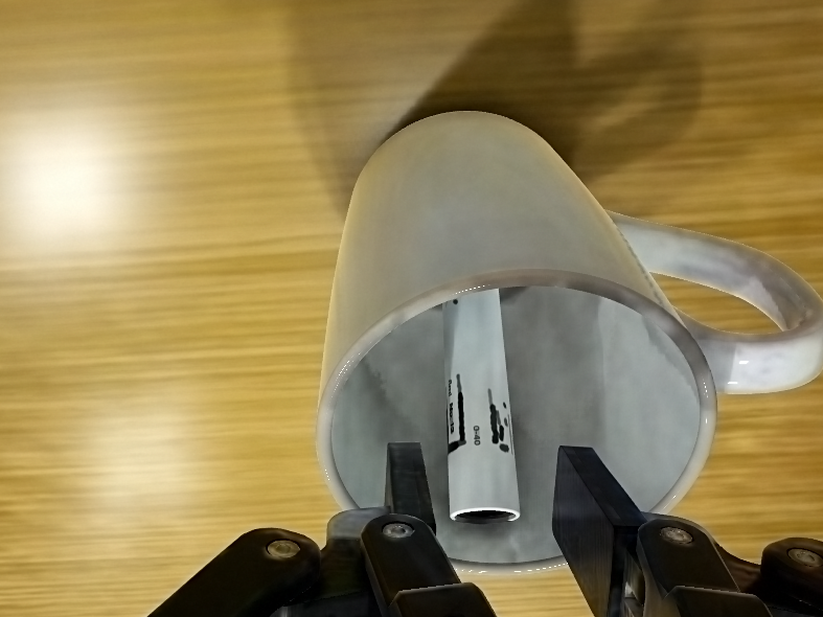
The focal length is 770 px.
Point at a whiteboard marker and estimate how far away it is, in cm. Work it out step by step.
Location: (465, 374)
Endpoints: (446, 408), (510, 405)
Span in pixels = sqrt((510 - 446)**2 + (408 - 405)**2) = 64 px
Actual span ~ 1.7 cm
Depth = focal length * actual span / span in pixels = 770 * 1.7 / 64 = 20.5 cm
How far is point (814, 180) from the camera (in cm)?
27.4
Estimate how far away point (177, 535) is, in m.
0.365
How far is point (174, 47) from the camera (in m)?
0.248
